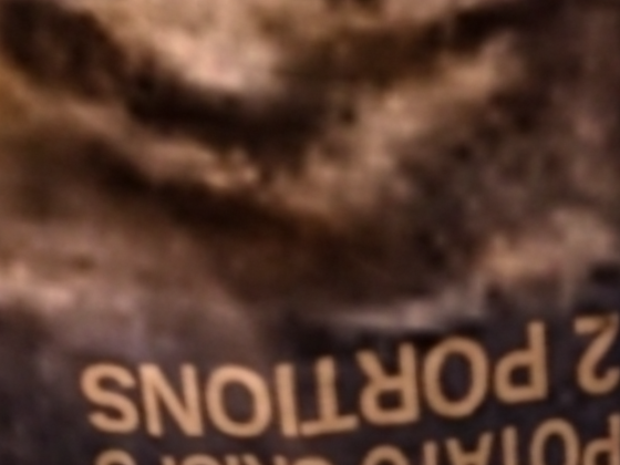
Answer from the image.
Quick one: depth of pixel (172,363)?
Pixel (172,363) sits about 140mm away.

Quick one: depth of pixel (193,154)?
Pixel (193,154) sits about 141mm away.

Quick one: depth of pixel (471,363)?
Pixel (471,363) sits about 140mm away.

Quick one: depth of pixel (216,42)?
Pixel (216,42) sits about 144mm away.

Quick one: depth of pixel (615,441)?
Pixel (615,441) sits about 143mm away.

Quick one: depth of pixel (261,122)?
Pixel (261,122) sits about 144mm away.

